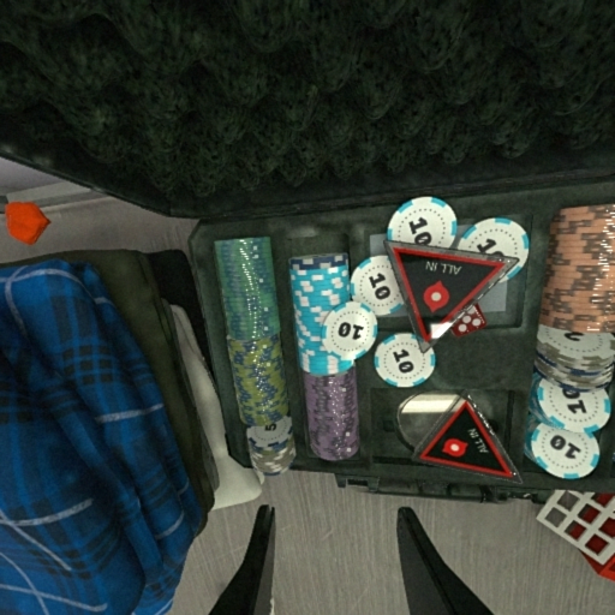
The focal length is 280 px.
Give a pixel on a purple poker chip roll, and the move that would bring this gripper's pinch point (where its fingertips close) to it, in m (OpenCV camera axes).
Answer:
(336, 435), offset (0.009, -0.010, 0.075)

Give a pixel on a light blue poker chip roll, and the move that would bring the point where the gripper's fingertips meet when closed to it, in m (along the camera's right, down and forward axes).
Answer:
[327, 280], offset (0.001, -0.117, 0.048)

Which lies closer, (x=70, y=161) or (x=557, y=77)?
(x=557, y=77)

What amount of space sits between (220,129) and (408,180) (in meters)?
0.104

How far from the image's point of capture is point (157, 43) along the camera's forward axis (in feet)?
0.215

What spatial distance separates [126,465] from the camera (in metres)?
0.160

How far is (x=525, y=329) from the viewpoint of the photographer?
0.559 feet

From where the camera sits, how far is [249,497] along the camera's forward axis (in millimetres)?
258

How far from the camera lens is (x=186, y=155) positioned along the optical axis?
0.135 metres

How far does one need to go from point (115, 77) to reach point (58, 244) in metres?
0.275

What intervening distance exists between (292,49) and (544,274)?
0.569 feet

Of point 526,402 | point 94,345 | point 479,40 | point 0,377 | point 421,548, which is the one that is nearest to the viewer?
point 479,40

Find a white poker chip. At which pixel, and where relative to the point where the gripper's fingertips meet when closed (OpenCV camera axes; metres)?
(406,356), offset (0.055, -0.068, 0.065)

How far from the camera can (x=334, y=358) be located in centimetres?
18.1

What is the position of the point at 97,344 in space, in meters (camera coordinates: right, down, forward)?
(-0.117, 0.021, 0.154)

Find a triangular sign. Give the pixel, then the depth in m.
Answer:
(452, 273), 0.153 m

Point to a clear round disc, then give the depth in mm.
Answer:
(424, 416), 210 mm

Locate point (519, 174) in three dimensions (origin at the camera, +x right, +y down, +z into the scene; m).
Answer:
(0.111, -0.069, 0.144)

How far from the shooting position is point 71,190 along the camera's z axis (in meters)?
0.300

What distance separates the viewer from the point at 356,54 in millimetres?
80

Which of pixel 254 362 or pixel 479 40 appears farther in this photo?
pixel 254 362

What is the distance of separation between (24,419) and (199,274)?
11.7 centimetres
